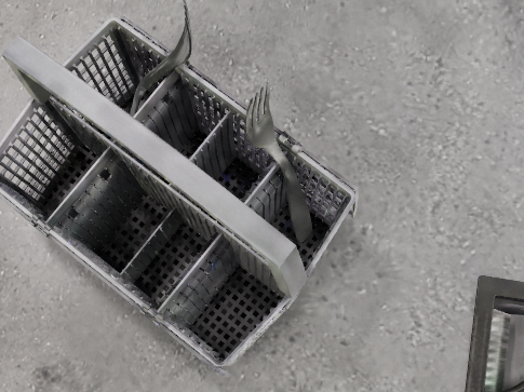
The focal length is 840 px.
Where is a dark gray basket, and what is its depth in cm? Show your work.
Location: (197, 181)
Edges: (2, 55), (300, 290)
Size in the image = sqrt((300 - 2)**2 + (290 - 55)**2) = 380 px
Actual size ~ 22.8 cm
Depth = focal length * actual size / size in the image = 840 * 22.8 / 380 = 50.4 cm
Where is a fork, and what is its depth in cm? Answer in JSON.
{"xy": [264, 123], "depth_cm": 55.1}
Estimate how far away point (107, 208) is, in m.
0.638
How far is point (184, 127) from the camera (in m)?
0.664
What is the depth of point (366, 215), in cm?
67.3
